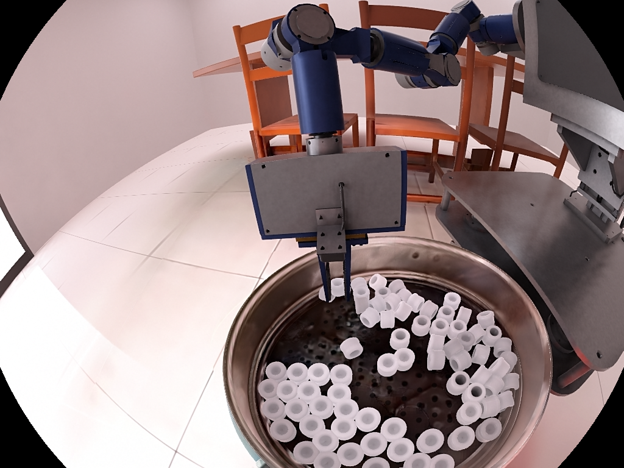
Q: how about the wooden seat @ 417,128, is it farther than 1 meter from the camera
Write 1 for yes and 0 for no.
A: 0
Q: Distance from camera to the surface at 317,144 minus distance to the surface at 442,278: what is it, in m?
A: -0.109
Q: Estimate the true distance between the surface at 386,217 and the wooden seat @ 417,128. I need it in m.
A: 0.764
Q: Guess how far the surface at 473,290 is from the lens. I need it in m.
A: 0.268
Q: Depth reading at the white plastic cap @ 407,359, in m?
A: 0.215
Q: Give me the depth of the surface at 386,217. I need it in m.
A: 0.225
